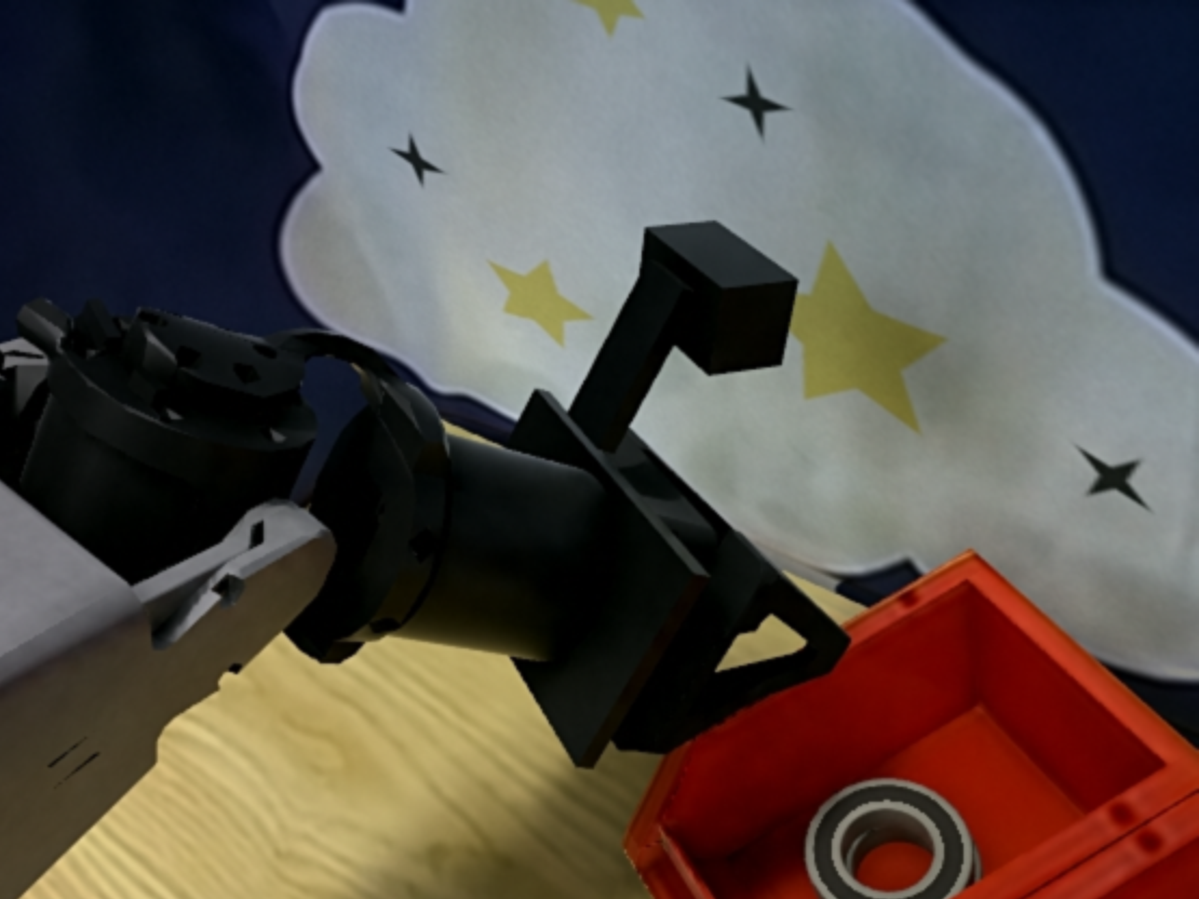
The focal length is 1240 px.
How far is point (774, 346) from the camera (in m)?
0.32
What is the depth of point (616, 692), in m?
0.33
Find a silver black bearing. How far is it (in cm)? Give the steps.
Pixel: (955, 850)
Edge pixels: (814, 894), (954, 808)
Size in pixels = sqrt((954 - 814)^2 + (894 - 808)^2) = 164 px
Physical size: about 5.6 cm
Depth = focal length * physical size / size in pixels = 1240 * 5.6 / 164 = 42.3 cm
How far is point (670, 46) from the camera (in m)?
0.41
